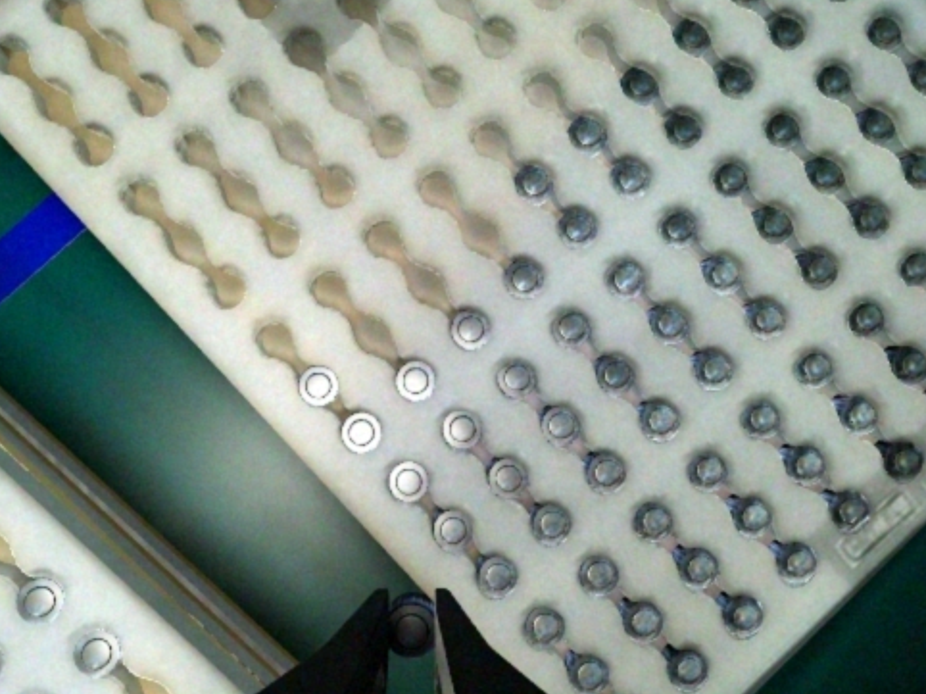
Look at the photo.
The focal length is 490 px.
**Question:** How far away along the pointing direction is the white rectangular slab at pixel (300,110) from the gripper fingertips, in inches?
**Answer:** about 2.2 in

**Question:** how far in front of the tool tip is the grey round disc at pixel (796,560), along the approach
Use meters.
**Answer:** about 0.033 m

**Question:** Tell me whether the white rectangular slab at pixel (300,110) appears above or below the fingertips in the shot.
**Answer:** above

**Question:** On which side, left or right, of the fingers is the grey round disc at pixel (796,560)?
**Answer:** right

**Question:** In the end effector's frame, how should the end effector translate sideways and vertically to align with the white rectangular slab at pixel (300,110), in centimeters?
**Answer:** left 3.5 cm, up 12.5 cm

